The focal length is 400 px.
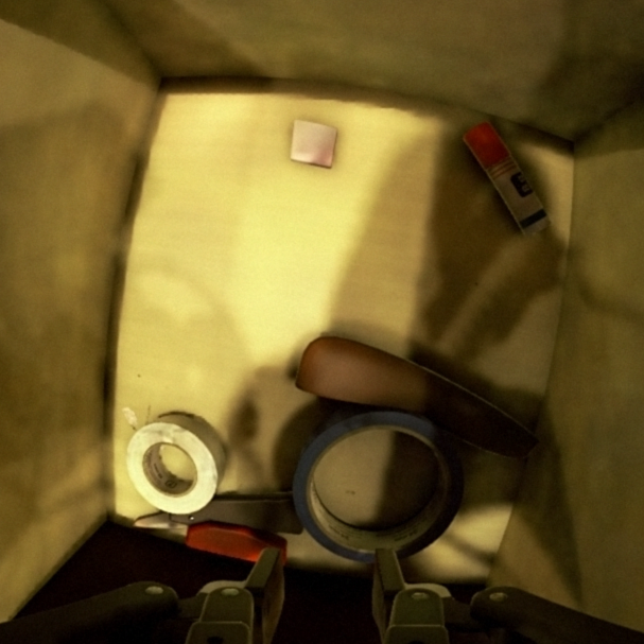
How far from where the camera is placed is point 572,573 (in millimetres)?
140

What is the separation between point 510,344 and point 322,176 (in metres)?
0.147

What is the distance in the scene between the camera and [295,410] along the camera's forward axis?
8.88 inches

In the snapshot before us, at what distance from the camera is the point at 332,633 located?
0.564 ft

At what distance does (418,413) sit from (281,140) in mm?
175

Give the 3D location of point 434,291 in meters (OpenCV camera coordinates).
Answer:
(0.063, -0.018, 0.219)

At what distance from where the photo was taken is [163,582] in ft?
0.622

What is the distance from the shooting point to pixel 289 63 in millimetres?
200

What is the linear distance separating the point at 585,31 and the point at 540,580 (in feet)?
0.894

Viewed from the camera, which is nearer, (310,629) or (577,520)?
(577,520)

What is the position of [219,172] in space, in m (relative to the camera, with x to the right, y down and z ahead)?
(-0.062, -0.090, 0.223)

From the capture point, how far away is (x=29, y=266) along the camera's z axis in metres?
0.148

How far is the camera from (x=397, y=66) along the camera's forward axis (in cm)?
18.6

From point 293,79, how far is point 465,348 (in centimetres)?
19.5

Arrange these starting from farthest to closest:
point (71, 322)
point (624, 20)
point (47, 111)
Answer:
point (71, 322) → point (47, 111) → point (624, 20)

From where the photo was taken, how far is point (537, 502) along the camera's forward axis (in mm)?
194
